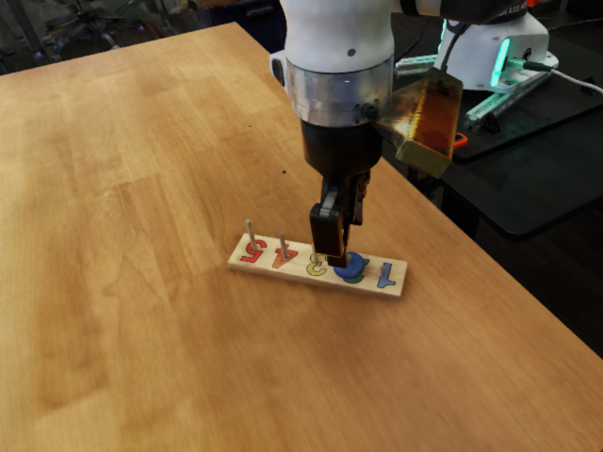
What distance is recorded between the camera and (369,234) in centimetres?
60.7

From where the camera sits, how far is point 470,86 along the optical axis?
770 millimetres

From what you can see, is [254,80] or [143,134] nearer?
[143,134]

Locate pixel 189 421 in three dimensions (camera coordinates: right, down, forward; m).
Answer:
(-0.107, 0.188, 0.447)

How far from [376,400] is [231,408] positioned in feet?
0.47

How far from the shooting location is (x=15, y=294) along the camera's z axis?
0.59m

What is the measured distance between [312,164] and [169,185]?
0.38m

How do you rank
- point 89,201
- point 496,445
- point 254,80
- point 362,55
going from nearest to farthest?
point 362,55 → point 496,445 → point 89,201 → point 254,80

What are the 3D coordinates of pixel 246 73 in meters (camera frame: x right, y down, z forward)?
(-0.117, -0.327, 0.992)

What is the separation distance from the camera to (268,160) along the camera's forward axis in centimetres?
75.1

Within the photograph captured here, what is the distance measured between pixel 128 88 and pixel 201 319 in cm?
65.4

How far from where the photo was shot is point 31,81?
105.0 cm

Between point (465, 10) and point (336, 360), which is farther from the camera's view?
point (336, 360)

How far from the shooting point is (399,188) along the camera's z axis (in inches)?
26.42

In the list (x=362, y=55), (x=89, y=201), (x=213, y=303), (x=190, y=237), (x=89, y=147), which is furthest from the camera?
(x=89, y=147)

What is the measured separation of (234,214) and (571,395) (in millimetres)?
461

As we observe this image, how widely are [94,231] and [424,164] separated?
0.50m

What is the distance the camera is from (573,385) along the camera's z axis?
43.4 centimetres

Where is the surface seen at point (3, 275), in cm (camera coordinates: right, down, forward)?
(-38.6, 6.4, 61.4)

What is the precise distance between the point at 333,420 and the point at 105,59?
1.01 metres

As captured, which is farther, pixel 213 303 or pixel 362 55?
pixel 213 303

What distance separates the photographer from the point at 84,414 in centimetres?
46.3

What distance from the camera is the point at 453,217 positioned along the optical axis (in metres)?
1.03
